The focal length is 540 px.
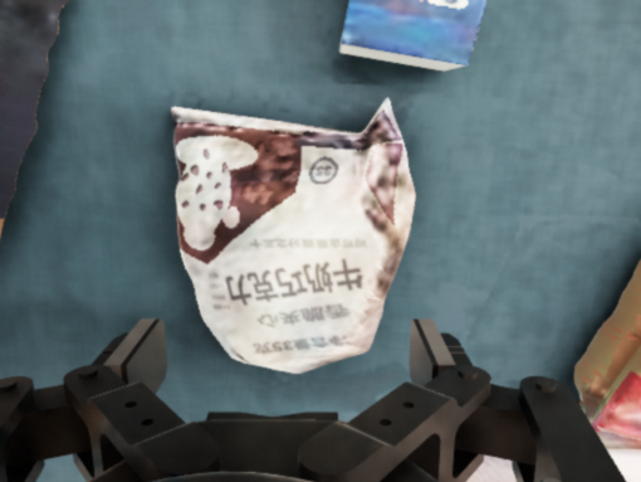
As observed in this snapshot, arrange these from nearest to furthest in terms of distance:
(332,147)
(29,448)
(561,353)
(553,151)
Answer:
(29,448), (332,147), (553,151), (561,353)

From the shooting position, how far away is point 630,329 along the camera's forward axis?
0.231 meters

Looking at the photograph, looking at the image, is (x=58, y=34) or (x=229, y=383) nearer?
(x=58, y=34)

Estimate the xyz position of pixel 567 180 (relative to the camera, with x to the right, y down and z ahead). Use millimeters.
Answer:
(109, -27, 242)

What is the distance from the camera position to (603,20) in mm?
226

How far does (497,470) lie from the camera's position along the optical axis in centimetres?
25.4

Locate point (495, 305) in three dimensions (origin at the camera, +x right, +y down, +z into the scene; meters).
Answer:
(0.082, 0.030, 0.256)

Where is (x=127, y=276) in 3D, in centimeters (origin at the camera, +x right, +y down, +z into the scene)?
(-9.0, 1.6, 25.5)

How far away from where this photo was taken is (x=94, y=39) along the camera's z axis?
231 millimetres

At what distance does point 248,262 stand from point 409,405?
10.8 cm

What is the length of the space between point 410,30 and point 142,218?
0.464 ft

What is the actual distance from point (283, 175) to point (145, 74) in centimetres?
7.9

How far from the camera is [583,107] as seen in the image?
234 mm

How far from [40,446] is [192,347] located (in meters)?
0.124

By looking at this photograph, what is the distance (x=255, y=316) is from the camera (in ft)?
0.732

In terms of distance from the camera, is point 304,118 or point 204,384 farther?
point 204,384

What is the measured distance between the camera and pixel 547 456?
0.375 ft

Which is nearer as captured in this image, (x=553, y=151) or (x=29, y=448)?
(x=29, y=448)

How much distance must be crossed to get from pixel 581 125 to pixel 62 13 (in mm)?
226

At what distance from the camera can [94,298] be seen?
0.847ft

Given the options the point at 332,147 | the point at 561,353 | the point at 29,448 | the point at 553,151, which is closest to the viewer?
the point at 29,448

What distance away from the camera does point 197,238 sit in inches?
8.54
